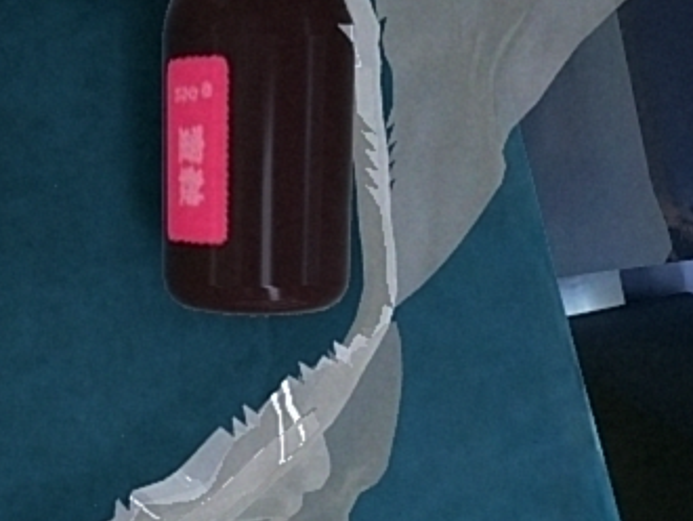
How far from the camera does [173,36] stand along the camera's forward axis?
0.30m

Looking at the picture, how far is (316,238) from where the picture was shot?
1.000 ft

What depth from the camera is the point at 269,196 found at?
0.976 ft

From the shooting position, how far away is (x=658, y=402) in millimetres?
571

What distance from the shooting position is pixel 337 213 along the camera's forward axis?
0.31 m

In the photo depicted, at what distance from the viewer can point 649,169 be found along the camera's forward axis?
608mm

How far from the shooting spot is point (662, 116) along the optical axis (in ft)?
1.93

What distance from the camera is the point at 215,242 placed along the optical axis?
300 mm
